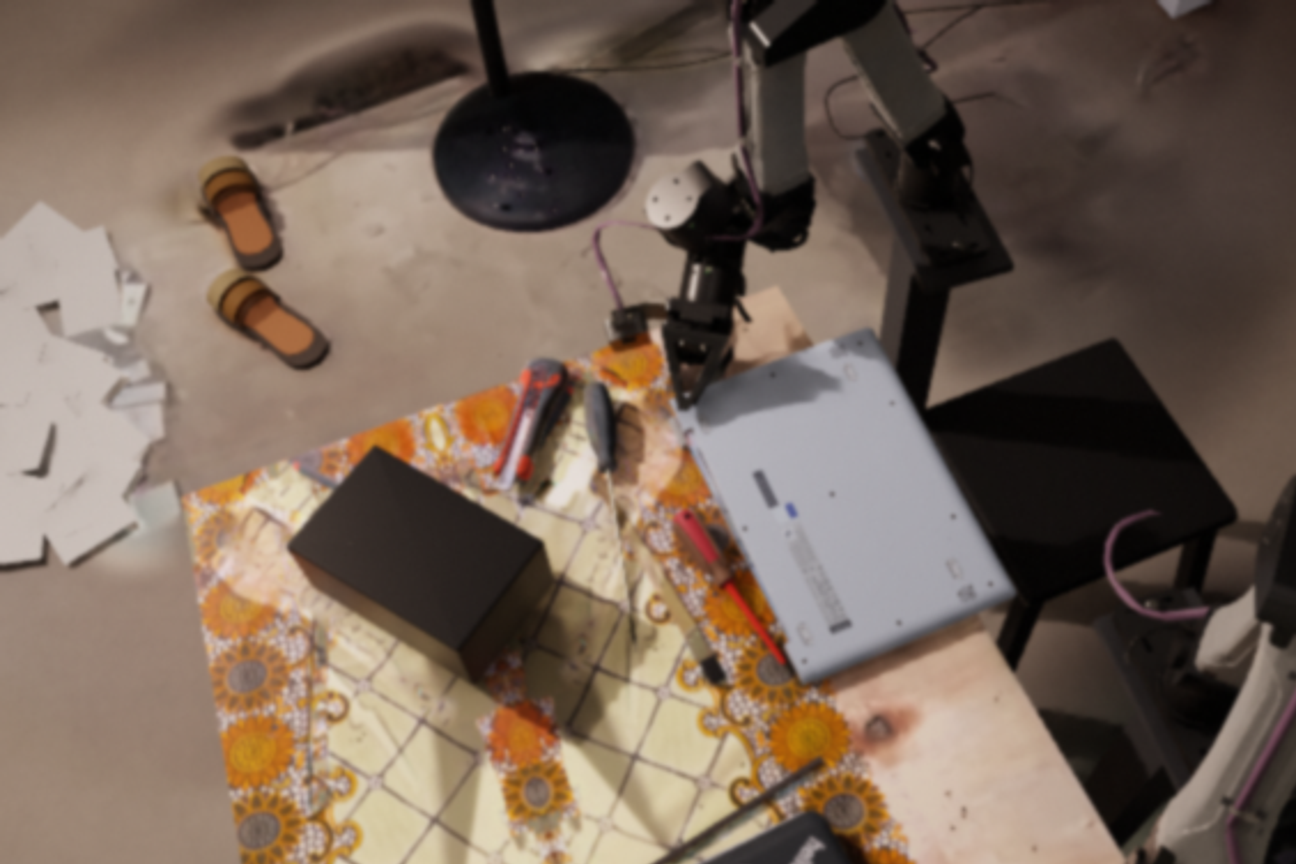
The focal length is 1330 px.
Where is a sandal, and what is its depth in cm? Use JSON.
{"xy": [228, 295], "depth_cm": 251.8}
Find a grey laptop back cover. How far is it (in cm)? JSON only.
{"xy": [800, 446], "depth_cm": 131.0}
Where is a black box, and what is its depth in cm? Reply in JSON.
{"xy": [373, 548], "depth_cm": 121.0}
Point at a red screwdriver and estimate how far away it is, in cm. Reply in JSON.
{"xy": [685, 520], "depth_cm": 128.8}
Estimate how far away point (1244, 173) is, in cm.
271.3
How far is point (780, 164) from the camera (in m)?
1.256
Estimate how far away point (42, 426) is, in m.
2.413
